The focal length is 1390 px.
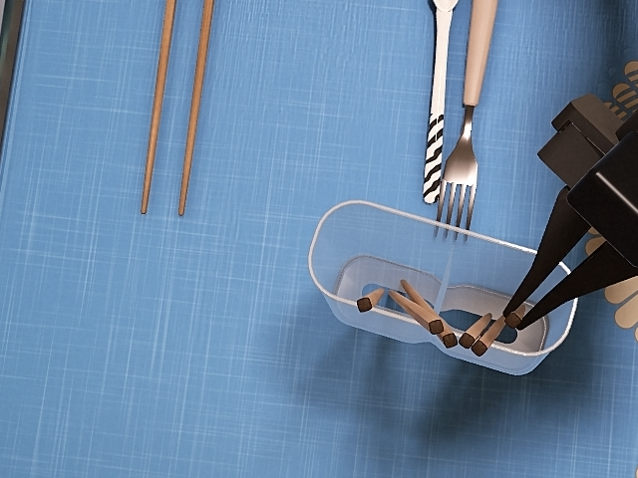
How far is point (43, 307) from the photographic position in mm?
903

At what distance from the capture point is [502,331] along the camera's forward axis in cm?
87.7

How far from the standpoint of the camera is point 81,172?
918 millimetres

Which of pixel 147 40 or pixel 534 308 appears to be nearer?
pixel 534 308

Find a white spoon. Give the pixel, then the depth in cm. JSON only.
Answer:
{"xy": [435, 179], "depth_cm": 89.2}

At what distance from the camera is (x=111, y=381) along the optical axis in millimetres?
890

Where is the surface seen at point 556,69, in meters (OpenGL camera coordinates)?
(0.156, 0.111, -0.906)

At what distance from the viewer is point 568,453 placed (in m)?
0.860

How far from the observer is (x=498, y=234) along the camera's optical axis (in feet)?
2.916

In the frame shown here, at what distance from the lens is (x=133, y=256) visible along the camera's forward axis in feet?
2.967

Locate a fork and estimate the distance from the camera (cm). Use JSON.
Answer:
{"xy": [478, 47], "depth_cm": 90.4}

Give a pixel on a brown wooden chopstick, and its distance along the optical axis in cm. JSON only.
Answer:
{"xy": [193, 114], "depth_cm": 91.3}

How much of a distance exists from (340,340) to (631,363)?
184 mm

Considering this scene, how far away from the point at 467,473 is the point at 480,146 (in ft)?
0.689

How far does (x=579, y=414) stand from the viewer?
2.834 feet

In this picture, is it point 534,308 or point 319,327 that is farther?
point 319,327

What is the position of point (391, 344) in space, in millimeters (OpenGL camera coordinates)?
(46, -67, -881)

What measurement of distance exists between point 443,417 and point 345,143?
189 millimetres

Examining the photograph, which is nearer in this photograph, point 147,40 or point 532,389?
point 532,389

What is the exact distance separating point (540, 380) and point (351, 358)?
0.120m
